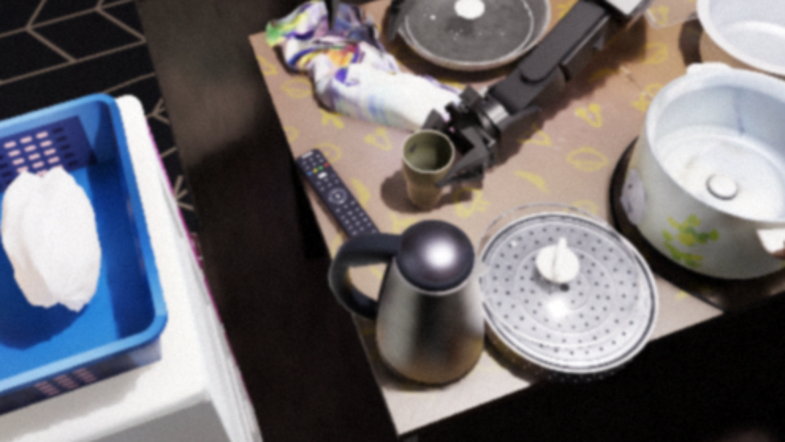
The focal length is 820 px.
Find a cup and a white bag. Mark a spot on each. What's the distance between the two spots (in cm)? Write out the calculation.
Cup: at (434, 146), depth ≈ 124.1 cm
White bag: at (35, 230), depth ≈ 72.2 cm
Offset in the image plane ≈ 43.3 cm
Depth offset = 124.1 − 72.2 = 51.9 cm
Straight-line distance = √(offset in the image plane² + depth offset²) = √(43.3² + 51.9²) = 67.6 cm
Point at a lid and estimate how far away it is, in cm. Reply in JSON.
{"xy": [537, 263], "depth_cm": 111.5}
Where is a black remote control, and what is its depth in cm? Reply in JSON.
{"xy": [334, 198], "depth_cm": 127.3}
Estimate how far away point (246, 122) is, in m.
2.368
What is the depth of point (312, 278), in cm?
202.8
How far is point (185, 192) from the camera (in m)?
2.177
